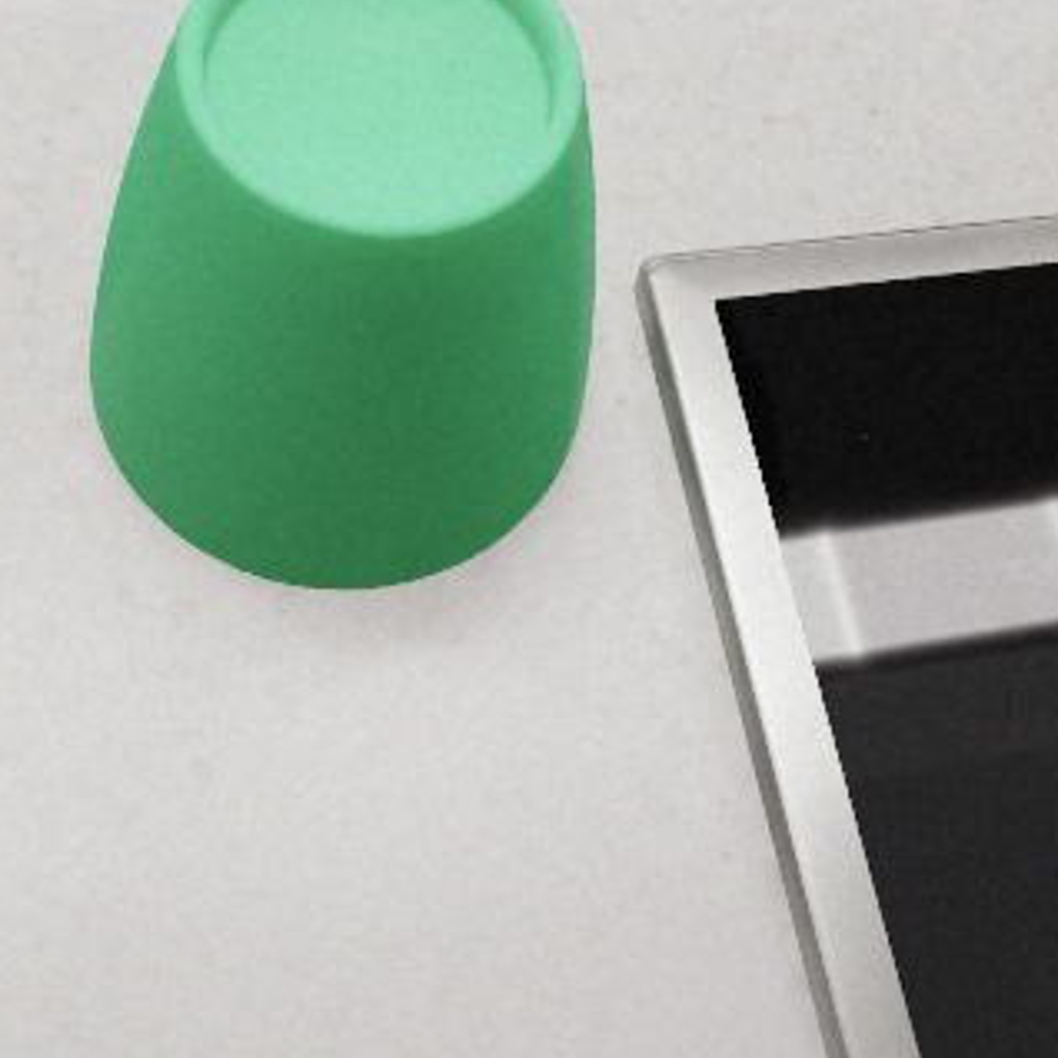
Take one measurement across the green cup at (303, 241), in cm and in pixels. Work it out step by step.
Real span ≈ 6.5 cm
Edge pixels: (110, 220), (595, 274)
Span in the image = √((595 − 110)² + (274 − 220)²) = 488 px
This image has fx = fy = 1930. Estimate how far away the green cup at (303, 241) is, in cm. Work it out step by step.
Distance from the camera = focal length × real span ÷ span in the image = 1930 × 6.5 ÷ 488 = 25.7 cm
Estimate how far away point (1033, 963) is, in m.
0.27
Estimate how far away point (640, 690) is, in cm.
28.6
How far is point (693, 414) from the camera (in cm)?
30.3
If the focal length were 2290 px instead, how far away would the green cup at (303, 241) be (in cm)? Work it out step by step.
Distance from the camera = focal length × real span ÷ span in the image = 2290 × 6.5 ÷ 488 = 30.5 cm
